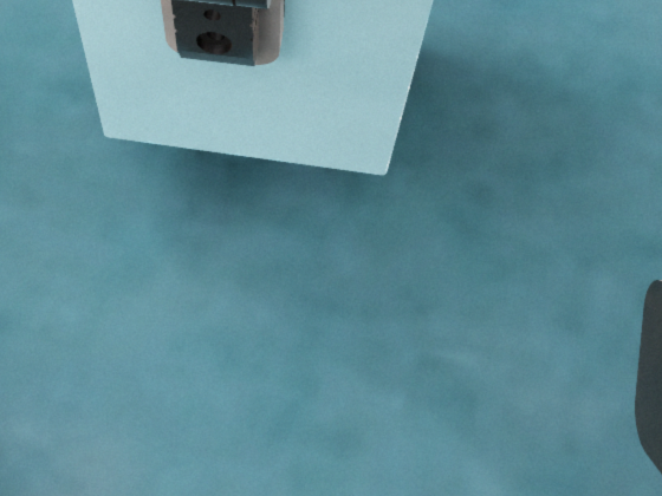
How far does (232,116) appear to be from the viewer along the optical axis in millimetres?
231

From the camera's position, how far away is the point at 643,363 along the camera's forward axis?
5.24 inches

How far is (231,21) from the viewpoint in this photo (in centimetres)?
17.9

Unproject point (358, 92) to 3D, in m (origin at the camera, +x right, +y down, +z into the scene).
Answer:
(0.006, -0.032, 0.217)

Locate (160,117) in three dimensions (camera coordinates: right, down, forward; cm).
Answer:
(-3.9, -3.0, 23.5)

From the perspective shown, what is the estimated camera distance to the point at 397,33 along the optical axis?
198 millimetres

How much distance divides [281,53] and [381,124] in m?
0.030

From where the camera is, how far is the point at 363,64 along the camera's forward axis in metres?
0.208

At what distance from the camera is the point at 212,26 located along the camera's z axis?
0.181 meters

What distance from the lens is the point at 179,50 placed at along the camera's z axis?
0.188 m

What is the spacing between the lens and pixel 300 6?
0.194 metres

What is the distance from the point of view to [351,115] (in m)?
0.225

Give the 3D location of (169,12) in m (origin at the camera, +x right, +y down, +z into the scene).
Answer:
(-0.030, -0.043, 0.190)
